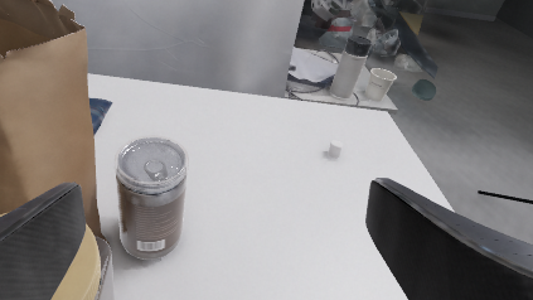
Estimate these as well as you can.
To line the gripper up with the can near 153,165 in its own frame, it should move 7 centimetres to the left and 8 centimetres down.
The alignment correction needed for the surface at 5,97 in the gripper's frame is 13 centimetres to the left and 2 centimetres up.
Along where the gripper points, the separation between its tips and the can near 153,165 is 18 centimetres.
